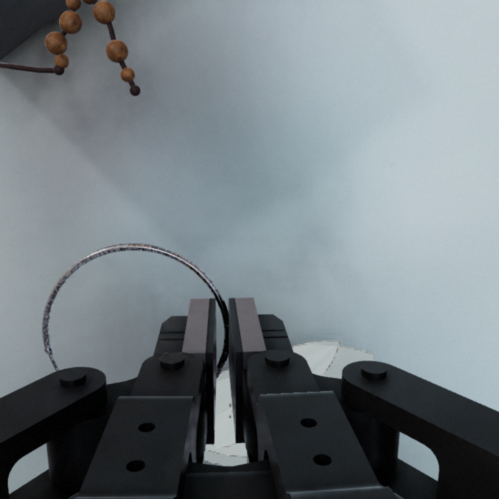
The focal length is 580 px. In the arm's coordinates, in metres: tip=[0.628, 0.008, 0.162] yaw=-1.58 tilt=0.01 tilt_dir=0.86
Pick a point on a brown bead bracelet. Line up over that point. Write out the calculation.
Brown bead bracelet: pixel (72, 18)
Spot straight below the gripper: (221, 250)
Offset right in the picture: about -0.041 m
Offset up in the picture: about 0.084 m
Picture right, in the arm's axes = (cos(yaw), sin(yaw)) = (cos(-1.58), sin(-1.58)) = (-0.009, -1.000)
Picture up, in the arm's axes = (-sin(yaw), cos(yaw)) = (1.000, -0.009)
Move = offset right * picture right + offset up * picture up = -0.041 * (-0.009, -1.000) + 0.084 * (1.000, -0.009) = (0.084, 0.040) m
Goal = tip + move = (0.628, 0.008) + (0.084, 0.040) = (0.712, 0.048) m
Distance to move = sqrt(0.084^2 + 0.040^2) = 0.093 m
Lined up to begin with (within 0.02 m)? 0.093 >= 0.02, so no
